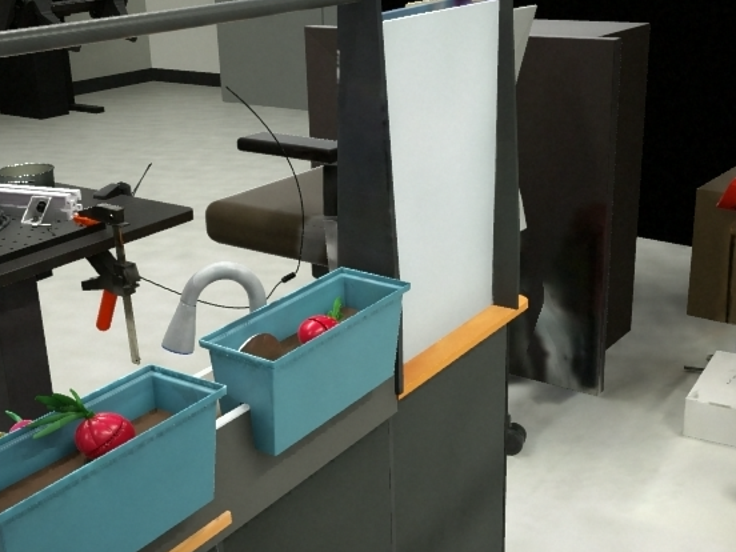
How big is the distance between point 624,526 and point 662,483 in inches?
7.67

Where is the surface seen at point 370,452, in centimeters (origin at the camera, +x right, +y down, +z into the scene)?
(0.3, 22.7, 131.1)

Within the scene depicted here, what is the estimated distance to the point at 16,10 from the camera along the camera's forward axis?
119.8 cm

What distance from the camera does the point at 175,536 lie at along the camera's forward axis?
3.283 feet

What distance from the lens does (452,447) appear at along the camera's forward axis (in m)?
1.511

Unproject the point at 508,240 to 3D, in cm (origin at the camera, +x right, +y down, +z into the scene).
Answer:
(21.3, -5.3, 154.7)

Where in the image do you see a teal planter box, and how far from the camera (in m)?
[144, 478], 0.897 m

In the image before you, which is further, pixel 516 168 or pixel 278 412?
pixel 516 168

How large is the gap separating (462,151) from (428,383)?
0.326 m

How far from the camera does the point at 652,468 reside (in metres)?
2.234

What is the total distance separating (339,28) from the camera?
1199 millimetres

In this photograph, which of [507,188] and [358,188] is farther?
[507,188]

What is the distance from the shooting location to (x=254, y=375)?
3.419 ft

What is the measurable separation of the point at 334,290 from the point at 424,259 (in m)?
0.194

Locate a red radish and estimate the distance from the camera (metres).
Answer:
[90, 435], 0.887 metres

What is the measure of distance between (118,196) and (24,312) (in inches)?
12.36

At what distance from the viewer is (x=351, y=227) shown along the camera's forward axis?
1.275 meters

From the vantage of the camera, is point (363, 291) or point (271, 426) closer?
point (271, 426)

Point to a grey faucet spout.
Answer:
(186, 334)

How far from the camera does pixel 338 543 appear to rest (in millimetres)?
1282
